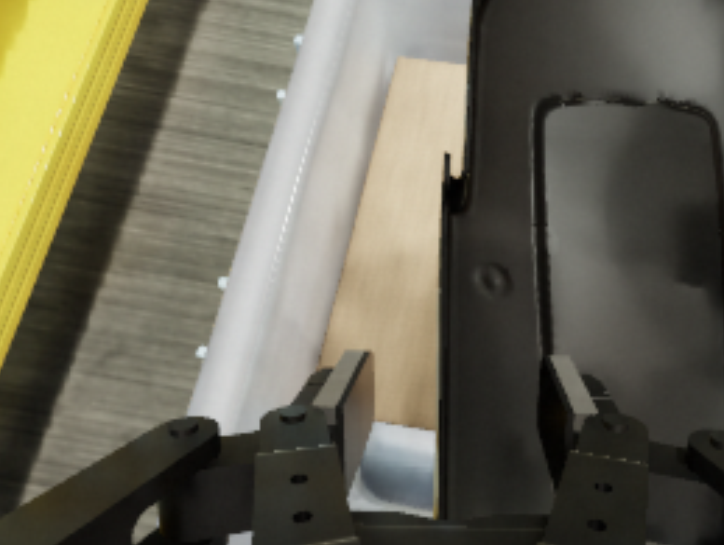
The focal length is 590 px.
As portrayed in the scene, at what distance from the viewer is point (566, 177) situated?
8.23 inches

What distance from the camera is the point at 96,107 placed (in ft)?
2.505

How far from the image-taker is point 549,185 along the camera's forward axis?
0.209 m

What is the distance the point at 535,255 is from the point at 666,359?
2.26 inches

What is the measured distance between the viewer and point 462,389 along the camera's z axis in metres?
0.187

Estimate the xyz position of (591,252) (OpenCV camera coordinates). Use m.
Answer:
(0.085, -0.007, 0.200)

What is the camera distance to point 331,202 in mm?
386

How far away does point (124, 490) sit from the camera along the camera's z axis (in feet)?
0.313

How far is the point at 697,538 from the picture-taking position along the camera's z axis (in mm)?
95

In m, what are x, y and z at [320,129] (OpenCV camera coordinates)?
(-0.016, -0.081, 0.351)

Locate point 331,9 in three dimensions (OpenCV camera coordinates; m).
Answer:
(-0.009, -0.157, 0.369)

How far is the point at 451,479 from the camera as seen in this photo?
0.585 ft

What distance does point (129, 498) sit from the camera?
0.311ft
